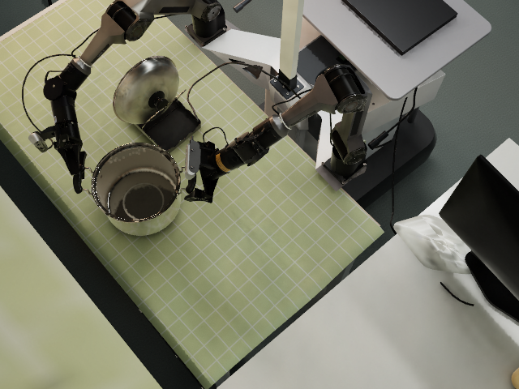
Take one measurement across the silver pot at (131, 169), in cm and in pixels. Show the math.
True size: about 24.1 cm
Opposite edges: (102, 158), (175, 216)
Apparent size = sqrt((175 - 102)^2 + (216 - 158)^2) = 93 px
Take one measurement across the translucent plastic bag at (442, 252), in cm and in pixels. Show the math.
True size: about 19.8 cm
Opposite edges: (410, 218), (462, 273)
Apparent size = sqrt((462 - 410)^2 + (273 - 218)^2) = 76 px
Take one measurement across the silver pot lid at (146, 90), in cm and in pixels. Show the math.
True size: about 21.4 cm
Opposite edges: (118, 119), (174, 63)
Apparent size = sqrt((174 - 118)^2 + (119 - 63)^2) = 79 px
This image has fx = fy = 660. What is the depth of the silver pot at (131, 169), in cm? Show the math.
Distance = focal length * true size / apparent size = 660 * 24.1 / 93 = 171.0 cm
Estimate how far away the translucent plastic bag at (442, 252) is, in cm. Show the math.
Distance = focal length * true size / apparent size = 660 * 19.8 / 76 = 171.9 cm
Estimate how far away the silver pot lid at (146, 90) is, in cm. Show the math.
Distance = focal length * true size / apparent size = 660 * 21.4 / 79 = 178.8 cm
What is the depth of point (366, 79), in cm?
203.6
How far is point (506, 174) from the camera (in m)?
1.839
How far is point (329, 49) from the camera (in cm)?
200.9
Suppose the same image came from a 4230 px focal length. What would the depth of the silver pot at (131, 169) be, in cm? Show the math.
Distance = focal length * true size / apparent size = 4230 * 24.1 / 93 = 1096.2 cm
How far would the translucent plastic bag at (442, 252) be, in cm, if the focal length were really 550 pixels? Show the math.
Distance = focal length * true size / apparent size = 550 * 19.8 / 76 = 143.3 cm
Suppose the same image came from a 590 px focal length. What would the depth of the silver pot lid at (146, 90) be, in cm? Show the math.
Distance = focal length * true size / apparent size = 590 * 21.4 / 79 = 159.8 cm
